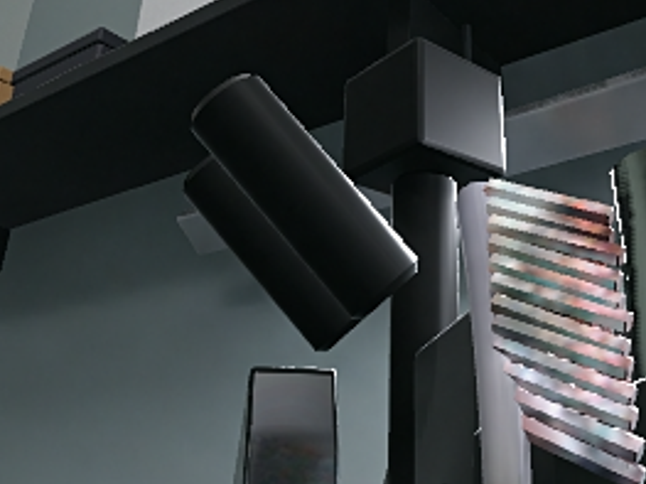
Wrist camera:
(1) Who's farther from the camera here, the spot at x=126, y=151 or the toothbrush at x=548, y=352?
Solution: spot at x=126, y=151
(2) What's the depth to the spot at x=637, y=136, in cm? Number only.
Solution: 46.4
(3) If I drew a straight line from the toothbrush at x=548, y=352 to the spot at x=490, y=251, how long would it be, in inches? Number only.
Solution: 0.5
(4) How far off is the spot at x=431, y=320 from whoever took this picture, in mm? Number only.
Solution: 313
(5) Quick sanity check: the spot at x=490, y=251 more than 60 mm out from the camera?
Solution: Yes
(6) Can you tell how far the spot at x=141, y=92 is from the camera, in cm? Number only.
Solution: 72.1
